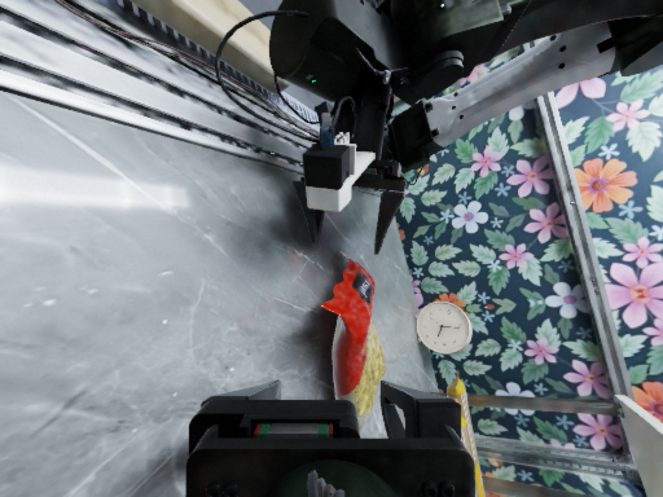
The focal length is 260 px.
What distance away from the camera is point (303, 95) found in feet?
1.408

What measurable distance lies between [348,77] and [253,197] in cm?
14.5

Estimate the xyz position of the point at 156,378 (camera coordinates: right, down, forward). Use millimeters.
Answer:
(-112, 83, 163)

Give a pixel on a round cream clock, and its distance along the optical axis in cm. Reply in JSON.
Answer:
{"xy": [437, 317], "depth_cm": 63.7}

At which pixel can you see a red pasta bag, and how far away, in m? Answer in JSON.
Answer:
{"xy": [358, 290], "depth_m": 0.288}

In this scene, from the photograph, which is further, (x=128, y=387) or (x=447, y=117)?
(x=447, y=117)

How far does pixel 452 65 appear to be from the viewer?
0.203 metres

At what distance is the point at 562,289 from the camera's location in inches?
24.70

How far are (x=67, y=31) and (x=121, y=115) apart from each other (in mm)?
52

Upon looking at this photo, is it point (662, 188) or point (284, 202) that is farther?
point (662, 188)

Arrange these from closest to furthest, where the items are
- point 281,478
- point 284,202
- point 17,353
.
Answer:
point 281,478 < point 17,353 < point 284,202

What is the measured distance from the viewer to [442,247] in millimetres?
756

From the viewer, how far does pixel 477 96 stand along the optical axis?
1.147 feet

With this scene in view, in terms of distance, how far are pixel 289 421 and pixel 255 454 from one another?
17mm

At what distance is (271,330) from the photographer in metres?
0.253

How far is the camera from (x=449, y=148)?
2.367ft

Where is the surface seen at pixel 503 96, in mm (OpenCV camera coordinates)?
(223, -198, 333)

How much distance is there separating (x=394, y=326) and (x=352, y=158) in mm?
417

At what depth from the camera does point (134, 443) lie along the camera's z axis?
147 mm
